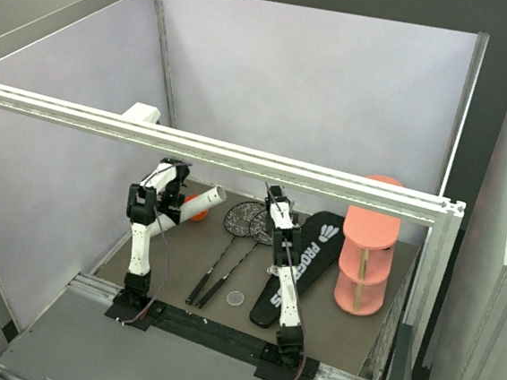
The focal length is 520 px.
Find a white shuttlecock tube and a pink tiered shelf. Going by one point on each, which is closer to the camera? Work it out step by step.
White shuttlecock tube: pixel (195, 205), depth: about 208.1 cm
Pink tiered shelf: pixel (365, 282), depth: about 183.2 cm
Compare the depths: 183.2 < 208.1
Closer: pink tiered shelf
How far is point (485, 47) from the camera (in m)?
1.601
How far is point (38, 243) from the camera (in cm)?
184.1
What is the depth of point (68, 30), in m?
1.703
